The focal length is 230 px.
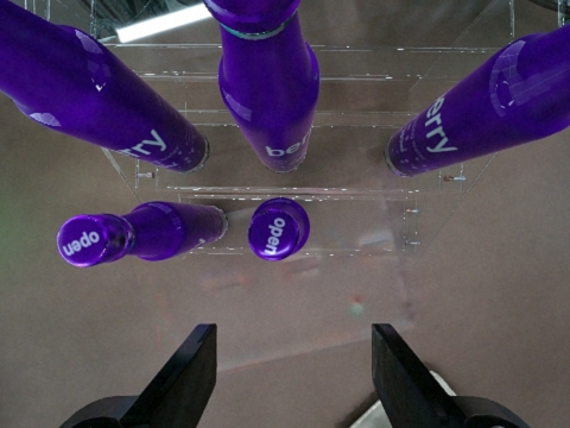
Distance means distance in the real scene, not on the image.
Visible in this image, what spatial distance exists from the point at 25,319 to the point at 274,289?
0.344 m

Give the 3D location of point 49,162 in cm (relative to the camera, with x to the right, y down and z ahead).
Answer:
(-32.1, -7.0, 32.2)

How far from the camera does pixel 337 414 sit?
30.9 cm

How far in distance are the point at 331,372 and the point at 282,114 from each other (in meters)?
0.342

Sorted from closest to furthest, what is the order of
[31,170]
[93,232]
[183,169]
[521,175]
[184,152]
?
[93,232], [184,152], [183,169], [521,175], [31,170]

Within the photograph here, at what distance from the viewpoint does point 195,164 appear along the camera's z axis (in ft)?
0.711

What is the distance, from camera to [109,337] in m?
0.321

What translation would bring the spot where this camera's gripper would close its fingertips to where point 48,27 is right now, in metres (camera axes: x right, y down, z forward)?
(-0.095, -0.122, 0.007)

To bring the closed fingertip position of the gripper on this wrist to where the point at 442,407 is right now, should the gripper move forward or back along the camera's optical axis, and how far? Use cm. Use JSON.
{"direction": "back", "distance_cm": 4.0}

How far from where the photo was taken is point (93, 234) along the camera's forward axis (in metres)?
0.123

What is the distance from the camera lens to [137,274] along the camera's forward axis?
31.8 cm

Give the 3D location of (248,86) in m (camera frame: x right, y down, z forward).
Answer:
(-0.014, -0.049, 0.088)

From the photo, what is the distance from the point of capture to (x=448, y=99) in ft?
0.428

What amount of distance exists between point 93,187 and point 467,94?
1.356 ft

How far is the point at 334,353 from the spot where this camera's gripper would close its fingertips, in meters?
0.274

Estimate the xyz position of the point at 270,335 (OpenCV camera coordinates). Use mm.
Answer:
(-20, 168, 312)

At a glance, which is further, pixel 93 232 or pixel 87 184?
pixel 87 184

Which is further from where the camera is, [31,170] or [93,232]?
[31,170]

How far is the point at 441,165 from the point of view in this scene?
16.7 centimetres

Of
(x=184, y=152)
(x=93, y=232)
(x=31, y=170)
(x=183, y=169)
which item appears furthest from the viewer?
(x=31, y=170)

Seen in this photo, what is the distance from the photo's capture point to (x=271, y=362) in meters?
0.312

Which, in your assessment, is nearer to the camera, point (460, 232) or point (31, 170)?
point (460, 232)

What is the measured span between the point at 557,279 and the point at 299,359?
0.373 metres

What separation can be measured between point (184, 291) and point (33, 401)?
256 mm

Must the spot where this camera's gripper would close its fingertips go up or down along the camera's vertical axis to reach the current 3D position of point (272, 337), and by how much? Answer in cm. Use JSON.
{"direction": "down", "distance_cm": 12.0}

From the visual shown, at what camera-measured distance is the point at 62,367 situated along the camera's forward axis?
0.323 metres

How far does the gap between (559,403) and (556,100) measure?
0.462 metres
